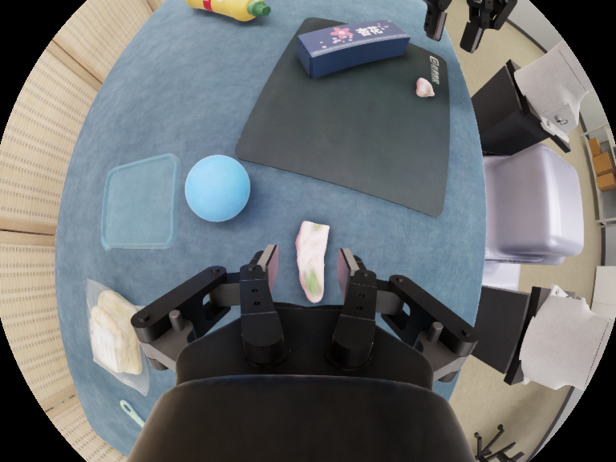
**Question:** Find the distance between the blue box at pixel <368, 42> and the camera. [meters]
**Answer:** about 0.199 meters

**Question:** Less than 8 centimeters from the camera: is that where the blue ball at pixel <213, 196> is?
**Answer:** no

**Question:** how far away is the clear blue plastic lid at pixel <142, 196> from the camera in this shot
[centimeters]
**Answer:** about 21.8 centimeters

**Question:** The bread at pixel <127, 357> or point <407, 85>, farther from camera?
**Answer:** point <407, 85>

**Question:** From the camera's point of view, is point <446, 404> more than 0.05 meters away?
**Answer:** no

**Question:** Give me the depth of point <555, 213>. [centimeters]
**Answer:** about 20.1 centimeters

